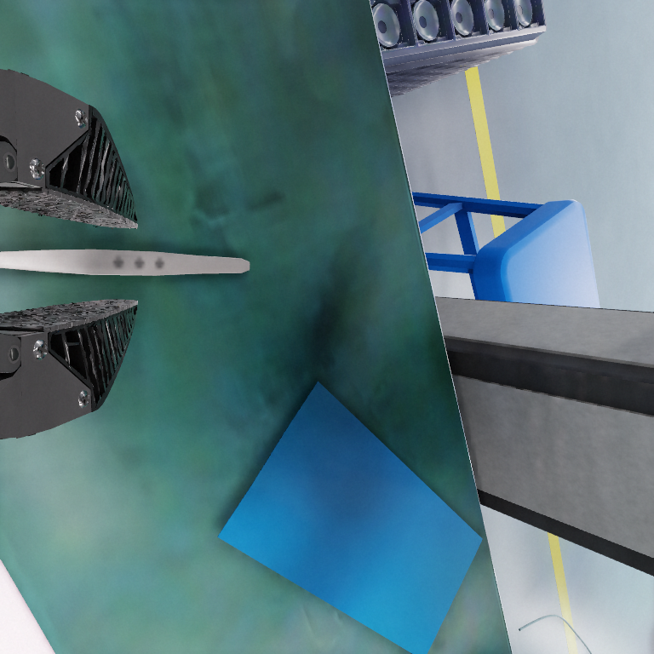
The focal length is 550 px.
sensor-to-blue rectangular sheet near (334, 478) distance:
28.4 cm
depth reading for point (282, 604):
27.5 cm
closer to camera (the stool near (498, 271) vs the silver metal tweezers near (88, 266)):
The silver metal tweezers
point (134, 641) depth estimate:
22.8 cm
